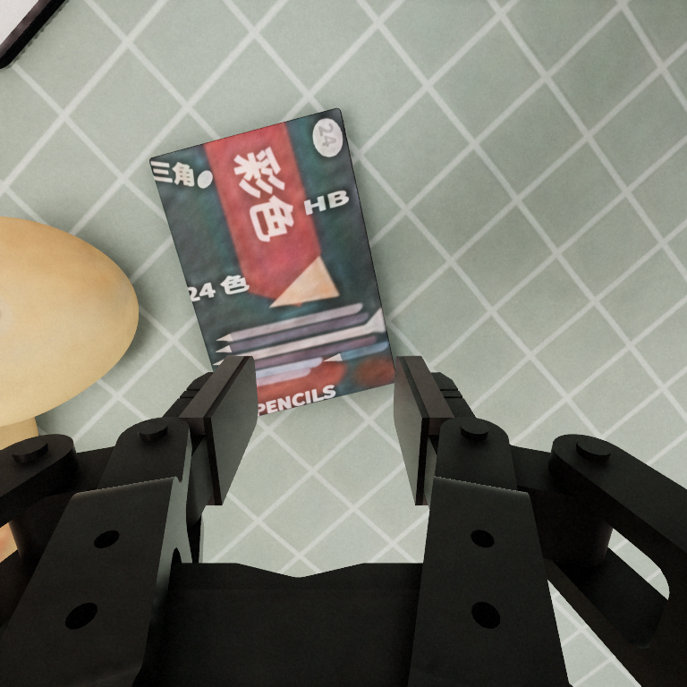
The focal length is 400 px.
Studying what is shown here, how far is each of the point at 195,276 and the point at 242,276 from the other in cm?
2.3

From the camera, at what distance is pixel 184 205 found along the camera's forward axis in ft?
0.622

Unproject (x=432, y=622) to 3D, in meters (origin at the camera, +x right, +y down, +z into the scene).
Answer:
(0.008, 0.025, 0.036)

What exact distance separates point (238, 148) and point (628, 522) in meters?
0.194

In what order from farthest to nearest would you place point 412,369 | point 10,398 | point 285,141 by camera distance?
point 285,141, point 10,398, point 412,369

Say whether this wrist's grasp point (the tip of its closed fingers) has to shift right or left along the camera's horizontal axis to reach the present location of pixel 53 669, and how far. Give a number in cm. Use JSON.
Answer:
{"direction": "left", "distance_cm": 1.8}

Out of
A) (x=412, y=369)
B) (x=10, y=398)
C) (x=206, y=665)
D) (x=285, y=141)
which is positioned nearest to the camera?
(x=206, y=665)

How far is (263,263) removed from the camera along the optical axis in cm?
19.6

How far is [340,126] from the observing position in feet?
0.603

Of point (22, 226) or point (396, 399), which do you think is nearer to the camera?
point (396, 399)

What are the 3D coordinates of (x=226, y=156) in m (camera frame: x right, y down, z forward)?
(-0.054, -0.086, 0.186)

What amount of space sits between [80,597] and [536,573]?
0.044m

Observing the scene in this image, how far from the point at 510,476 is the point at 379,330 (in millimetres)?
145

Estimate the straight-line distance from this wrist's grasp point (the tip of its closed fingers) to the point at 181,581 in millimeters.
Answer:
70

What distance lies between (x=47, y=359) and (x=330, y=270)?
123 mm

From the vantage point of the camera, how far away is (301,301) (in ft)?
0.657

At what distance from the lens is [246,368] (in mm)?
108

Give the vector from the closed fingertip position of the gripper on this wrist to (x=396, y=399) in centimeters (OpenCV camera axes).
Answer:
(2.1, 0.2, 0.0)

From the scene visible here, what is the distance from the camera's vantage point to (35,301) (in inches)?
5.78

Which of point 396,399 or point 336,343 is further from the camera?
point 336,343

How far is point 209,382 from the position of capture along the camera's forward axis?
0.096 metres

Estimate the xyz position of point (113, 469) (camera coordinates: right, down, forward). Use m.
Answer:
(-0.037, 0.020, 0.064)

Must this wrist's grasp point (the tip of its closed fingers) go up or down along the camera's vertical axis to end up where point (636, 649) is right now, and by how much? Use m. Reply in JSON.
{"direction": "down", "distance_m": 0.029}

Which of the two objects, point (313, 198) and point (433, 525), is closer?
point (433, 525)

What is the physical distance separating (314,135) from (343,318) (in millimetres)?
86

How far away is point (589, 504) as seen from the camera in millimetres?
62

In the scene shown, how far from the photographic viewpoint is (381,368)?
209 millimetres
